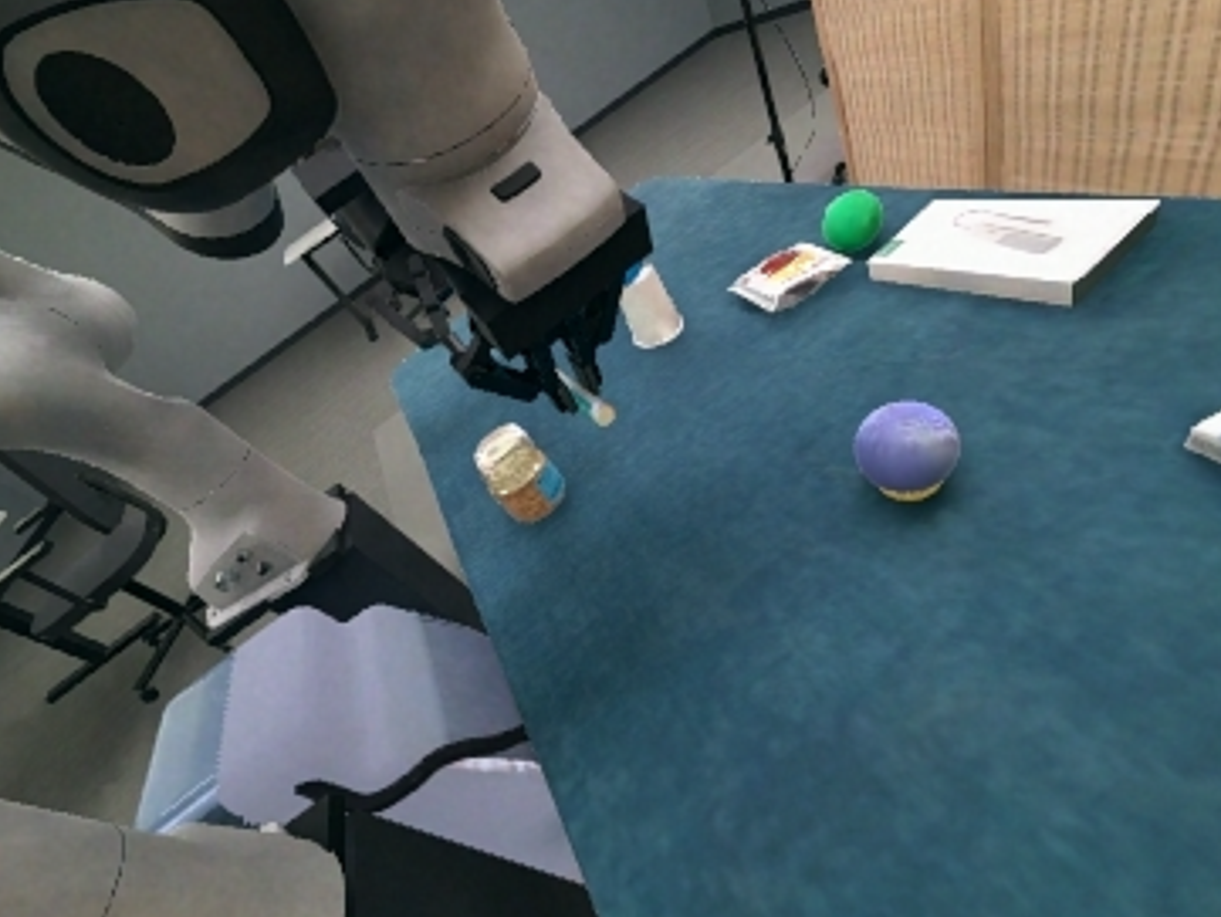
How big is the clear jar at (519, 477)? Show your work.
Physical span ≈ 9.2 cm
Opposite edges: (492, 450), (552, 510)
Span in the image = √((552 − 492)² + (510 − 450)²) = 85 px
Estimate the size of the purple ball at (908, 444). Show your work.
Physical span ≈ 5.8 cm
Opposite edges: (908, 403), (908, 493)
Span in the image = 493 − 403 = 90 px
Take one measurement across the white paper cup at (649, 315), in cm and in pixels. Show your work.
Physical span ≈ 8.0 cm
Opposite edges: (632, 283), (664, 341)
Span in the image = √((664 − 632)² + (341 − 283)²) = 66 px
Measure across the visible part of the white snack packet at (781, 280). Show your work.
Physical span ≈ 9.6 cm
Opposite edges: (753, 300), (828, 250)
Span in the image = √((828 − 753)² + (300 − 250)²) = 90 px
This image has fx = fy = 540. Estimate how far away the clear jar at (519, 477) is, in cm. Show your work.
Depth = focal length × physical span / span in the image = 540 × 9.2 / 85 = 58.4 cm
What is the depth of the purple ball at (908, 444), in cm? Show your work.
Depth = focal length × physical span / span in the image = 540 × 5.8 / 90 = 34.8 cm
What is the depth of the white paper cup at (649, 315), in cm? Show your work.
Depth = focal length × physical span / span in the image = 540 × 8.0 / 66 = 65.5 cm
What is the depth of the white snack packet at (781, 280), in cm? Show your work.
Depth = focal length × physical span / span in the image = 540 × 9.6 / 90 = 57.6 cm
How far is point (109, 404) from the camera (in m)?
0.54
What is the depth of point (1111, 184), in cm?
97.3
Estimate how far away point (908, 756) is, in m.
0.29
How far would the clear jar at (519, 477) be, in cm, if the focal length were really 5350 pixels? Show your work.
Depth = focal length × physical span / span in the image = 5350 × 9.2 / 85 = 579.1 cm
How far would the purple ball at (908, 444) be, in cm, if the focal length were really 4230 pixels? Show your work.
Depth = focal length × physical span / span in the image = 4230 × 5.8 / 90 = 272.6 cm
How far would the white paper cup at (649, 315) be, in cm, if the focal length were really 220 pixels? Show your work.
Depth = focal length × physical span / span in the image = 220 × 8.0 / 66 = 26.7 cm
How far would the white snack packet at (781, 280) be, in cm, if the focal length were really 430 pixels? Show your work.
Depth = focal length × physical span / span in the image = 430 × 9.6 / 90 = 45.9 cm
